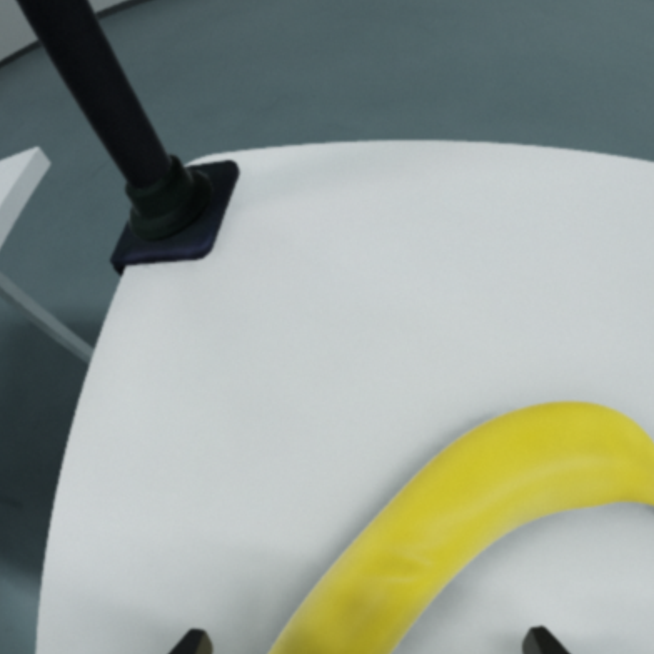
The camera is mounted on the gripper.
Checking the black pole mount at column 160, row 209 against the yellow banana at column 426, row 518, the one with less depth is the yellow banana.
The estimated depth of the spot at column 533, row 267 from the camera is 188 millimetres.
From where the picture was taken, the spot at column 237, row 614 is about 139 millimetres away.
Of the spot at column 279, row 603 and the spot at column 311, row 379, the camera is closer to the spot at column 279, row 603.
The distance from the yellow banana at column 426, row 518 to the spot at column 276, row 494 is 65 millimetres.
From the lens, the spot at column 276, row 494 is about 160 millimetres away.
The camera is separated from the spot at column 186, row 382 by 192 millimetres.
